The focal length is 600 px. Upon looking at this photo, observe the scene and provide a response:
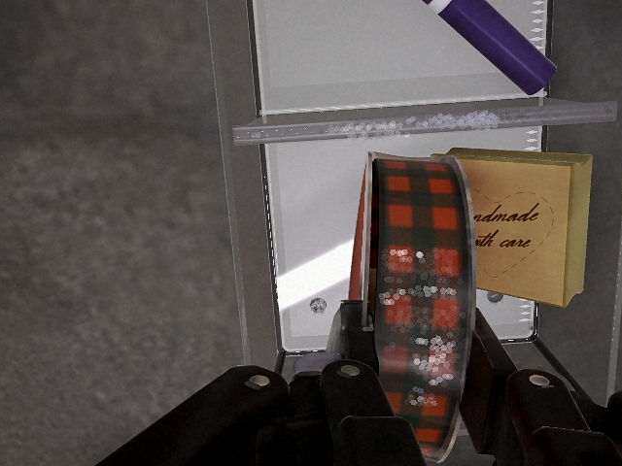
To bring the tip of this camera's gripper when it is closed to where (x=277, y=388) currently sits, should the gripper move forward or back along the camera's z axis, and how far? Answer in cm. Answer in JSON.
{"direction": "back", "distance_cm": 5.5}

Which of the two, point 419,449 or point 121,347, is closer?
point 419,449

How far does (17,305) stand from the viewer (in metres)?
0.26

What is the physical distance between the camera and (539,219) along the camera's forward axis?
0.20 meters

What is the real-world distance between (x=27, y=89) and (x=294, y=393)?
17.6 cm

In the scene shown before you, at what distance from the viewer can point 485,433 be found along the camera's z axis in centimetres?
13.5

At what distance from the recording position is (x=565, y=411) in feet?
0.37

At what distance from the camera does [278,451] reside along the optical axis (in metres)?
0.12

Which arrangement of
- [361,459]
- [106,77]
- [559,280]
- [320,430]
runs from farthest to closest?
[106,77] → [559,280] → [320,430] → [361,459]

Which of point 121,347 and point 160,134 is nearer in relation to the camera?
point 160,134

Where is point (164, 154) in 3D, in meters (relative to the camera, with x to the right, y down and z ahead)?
(-0.059, -0.032, 0.243)

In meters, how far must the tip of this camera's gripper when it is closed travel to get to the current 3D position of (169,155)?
0.13

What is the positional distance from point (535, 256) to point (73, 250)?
18.5cm

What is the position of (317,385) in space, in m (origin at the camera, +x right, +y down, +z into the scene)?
(0.001, 0.032, 0.127)

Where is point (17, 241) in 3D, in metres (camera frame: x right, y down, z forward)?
(-0.124, 0.004, 0.254)

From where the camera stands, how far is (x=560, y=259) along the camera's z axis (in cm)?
20.1

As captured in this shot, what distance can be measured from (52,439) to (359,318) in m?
0.20

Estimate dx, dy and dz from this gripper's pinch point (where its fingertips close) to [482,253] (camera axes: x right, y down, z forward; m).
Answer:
(0.036, -0.022, 0.051)

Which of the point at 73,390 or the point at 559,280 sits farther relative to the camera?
the point at 73,390

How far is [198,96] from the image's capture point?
0.23 meters

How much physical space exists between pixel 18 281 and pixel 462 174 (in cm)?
19.5

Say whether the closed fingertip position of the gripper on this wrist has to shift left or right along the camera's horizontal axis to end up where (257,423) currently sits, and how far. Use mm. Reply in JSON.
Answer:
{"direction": "left", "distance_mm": 37}

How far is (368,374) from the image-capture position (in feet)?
0.40

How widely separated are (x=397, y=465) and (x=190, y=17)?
0.19 m

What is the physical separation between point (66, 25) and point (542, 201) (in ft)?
0.61

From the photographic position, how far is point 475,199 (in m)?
0.22

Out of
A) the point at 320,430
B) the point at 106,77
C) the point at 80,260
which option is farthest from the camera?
the point at 80,260
